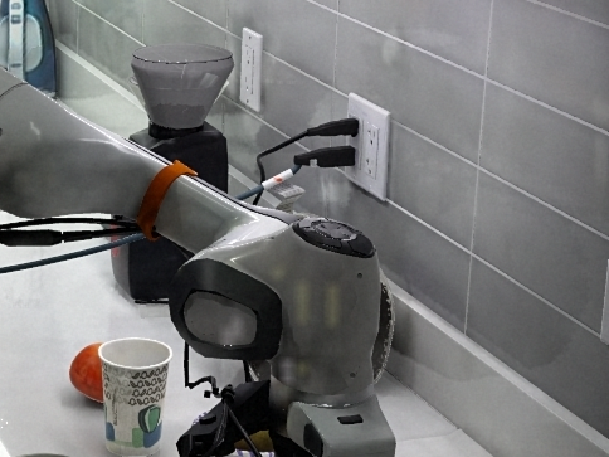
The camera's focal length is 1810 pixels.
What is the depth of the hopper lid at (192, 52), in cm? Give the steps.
Real size: about 13.7 cm
Endpoints: (132, 52), (232, 52)
Apparent size = 232 - 132 = 100 px
Distance = focal length * real size / apparent size = 1810 * 13.7 / 100 = 248.0 cm
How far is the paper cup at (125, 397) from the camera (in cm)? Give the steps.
Real size: about 6.9 cm
Endpoints: (103, 397), (164, 397)
Apparent size = 164 - 103 = 61 px
Distance = focal length * real size / apparent size = 1810 * 6.9 / 61 = 204.7 cm
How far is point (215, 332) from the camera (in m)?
1.512
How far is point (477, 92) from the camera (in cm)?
204.5
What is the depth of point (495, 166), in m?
2.022
